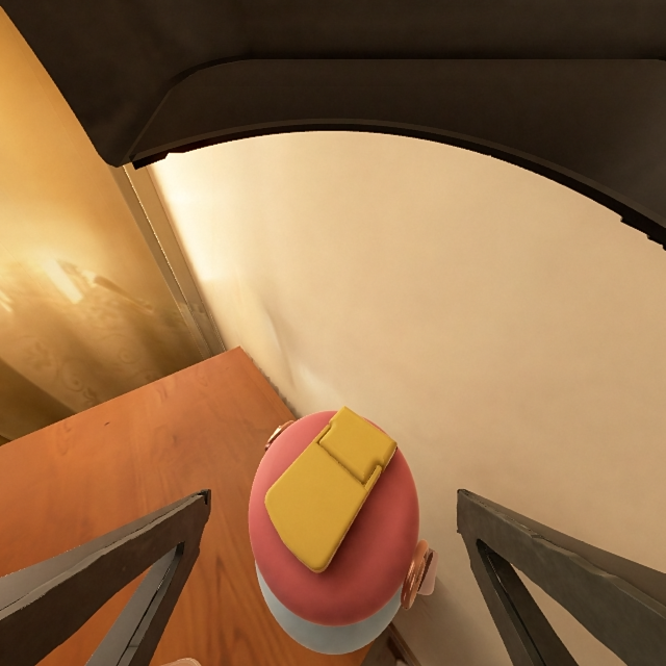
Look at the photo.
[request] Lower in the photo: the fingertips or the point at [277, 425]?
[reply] The fingertips are lower in the photo.
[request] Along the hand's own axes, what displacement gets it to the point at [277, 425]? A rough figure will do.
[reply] In the end effector's own frame, reaching the point at [277, 425] takes a move of 0.09 m to the left, 0.10 m down and 0.27 m forward.
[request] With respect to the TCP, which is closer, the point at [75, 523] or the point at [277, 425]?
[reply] It would be the point at [277, 425].
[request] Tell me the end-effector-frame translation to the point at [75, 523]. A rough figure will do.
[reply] The TCP reaches the point at [75, 523] after a tool-frame translation of 0.31 m to the left, 0.17 m down and 0.17 m forward.
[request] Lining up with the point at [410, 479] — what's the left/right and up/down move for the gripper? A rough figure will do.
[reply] Move the gripper 0.03 m to the right and 0.00 m up.
